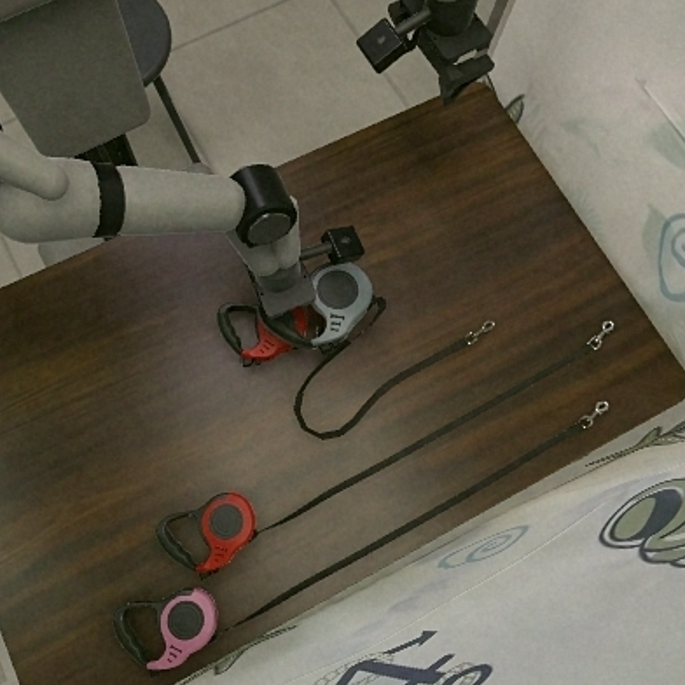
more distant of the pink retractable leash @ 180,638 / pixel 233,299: pixel 233,299
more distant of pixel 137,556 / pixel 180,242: pixel 180,242
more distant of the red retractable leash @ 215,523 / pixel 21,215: the red retractable leash @ 215,523
